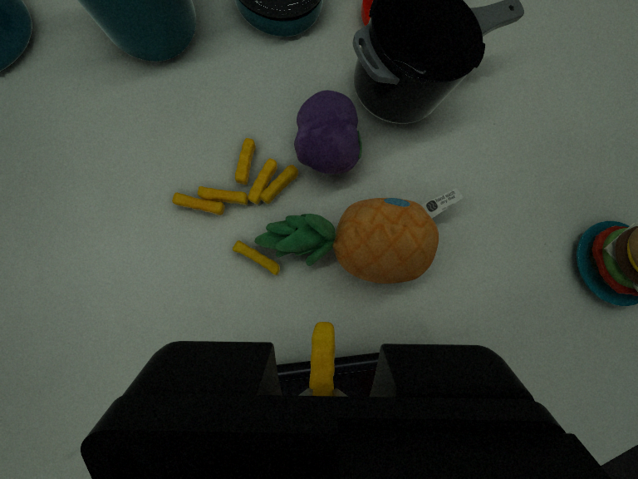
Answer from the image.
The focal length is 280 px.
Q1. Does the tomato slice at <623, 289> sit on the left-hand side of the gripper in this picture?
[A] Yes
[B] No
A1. B

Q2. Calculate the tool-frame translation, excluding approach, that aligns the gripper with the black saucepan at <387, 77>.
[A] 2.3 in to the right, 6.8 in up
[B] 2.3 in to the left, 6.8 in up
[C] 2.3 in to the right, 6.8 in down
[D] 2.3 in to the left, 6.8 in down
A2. A

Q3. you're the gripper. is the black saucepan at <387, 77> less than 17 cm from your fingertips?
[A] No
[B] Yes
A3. A

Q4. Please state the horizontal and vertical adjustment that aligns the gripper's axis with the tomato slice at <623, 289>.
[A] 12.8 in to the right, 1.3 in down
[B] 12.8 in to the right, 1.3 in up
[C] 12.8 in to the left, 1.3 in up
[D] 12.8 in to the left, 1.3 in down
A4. A

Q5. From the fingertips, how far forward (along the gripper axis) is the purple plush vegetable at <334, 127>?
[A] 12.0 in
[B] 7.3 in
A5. B

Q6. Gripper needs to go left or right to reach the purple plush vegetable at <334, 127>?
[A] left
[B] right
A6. B

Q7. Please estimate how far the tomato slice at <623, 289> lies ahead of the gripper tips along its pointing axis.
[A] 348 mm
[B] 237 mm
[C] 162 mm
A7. C

